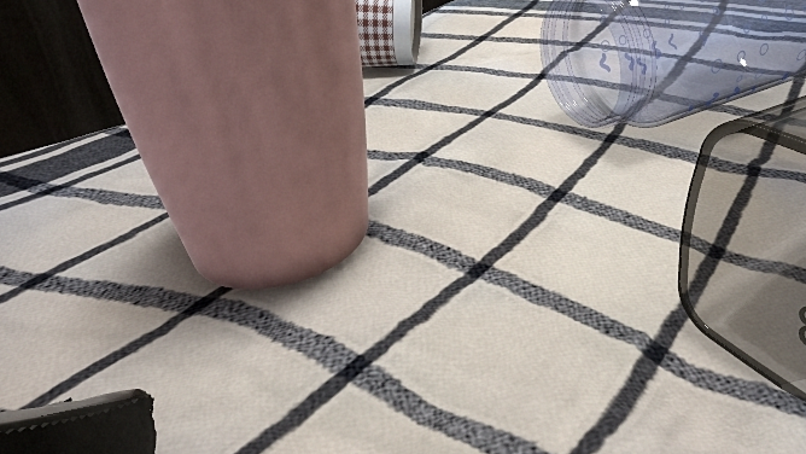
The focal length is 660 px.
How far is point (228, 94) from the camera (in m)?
0.166
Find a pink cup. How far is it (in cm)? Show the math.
Location: (249, 158)
Edges: (119, 109), (362, 77)
Size in pixels = sqrt((362 - 119)**2 + (109 - 77)**2) = 245 px
Physical size ~ 6.5 cm
Distance from the camera = focal length * physical size / size in pixels = 660 * 6.5 / 245 = 17.5 cm
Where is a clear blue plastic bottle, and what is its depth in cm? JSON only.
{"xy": [782, 3], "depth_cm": 27.0}
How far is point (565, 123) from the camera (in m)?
0.301
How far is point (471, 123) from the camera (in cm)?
30.1
